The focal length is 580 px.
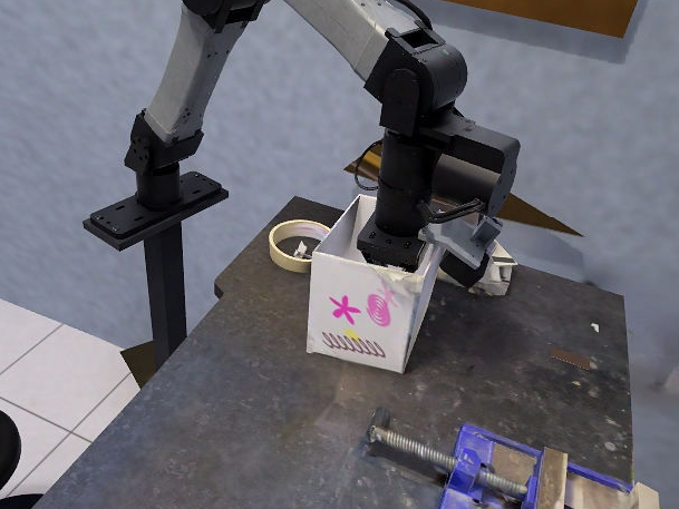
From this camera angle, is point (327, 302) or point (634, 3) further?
point (634, 3)

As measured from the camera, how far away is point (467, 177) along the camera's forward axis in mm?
518

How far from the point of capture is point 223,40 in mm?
655

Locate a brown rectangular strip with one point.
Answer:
(578, 361)

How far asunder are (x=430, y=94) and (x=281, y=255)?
0.359 metres

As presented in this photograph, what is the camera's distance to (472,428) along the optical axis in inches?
24.09

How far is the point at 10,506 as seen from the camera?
51.79 inches

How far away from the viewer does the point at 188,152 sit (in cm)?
81.2

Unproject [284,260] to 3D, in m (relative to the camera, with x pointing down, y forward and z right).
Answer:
(0.008, 0.789, -0.074)

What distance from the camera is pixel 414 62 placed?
49.4 cm

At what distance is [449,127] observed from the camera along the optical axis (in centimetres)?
52.7

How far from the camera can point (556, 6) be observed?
0.849 meters

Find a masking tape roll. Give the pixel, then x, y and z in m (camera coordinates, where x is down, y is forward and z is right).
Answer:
(300, 224), at (-0.044, 0.854, -0.057)

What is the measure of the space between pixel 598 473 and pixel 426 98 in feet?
1.337

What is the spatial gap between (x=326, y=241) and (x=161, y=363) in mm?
590

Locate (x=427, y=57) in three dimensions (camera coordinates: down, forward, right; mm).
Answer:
(-170, 500, 76)

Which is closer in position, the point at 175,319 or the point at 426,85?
the point at 426,85

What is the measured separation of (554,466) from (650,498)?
0.276 ft
